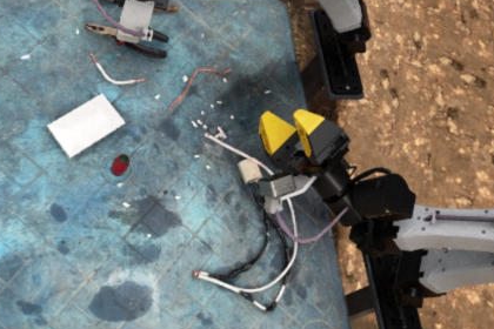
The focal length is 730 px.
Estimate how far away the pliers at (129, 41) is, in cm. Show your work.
Real size ~ 16.0 cm
Edges: (88, 23), (164, 58)
Size in the image = sqrt((164 - 88)**2 + (58 - 23)**2) = 84 px
Depth = focal length * real size / size in the image = 730 * 16.0 / 84 = 139.0 cm
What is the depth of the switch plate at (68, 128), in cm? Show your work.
Real size ~ 12.2 cm
Edges: (57, 142), (113, 108)
Size in the image = sqrt((113 - 57)**2 + (142 - 108)**2) = 66 px
Depth = focal length * real size / size in the image = 730 * 12.2 / 66 = 134.9 cm
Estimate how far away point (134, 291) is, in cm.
121.8
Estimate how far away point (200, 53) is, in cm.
145.7
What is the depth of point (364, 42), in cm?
141.3
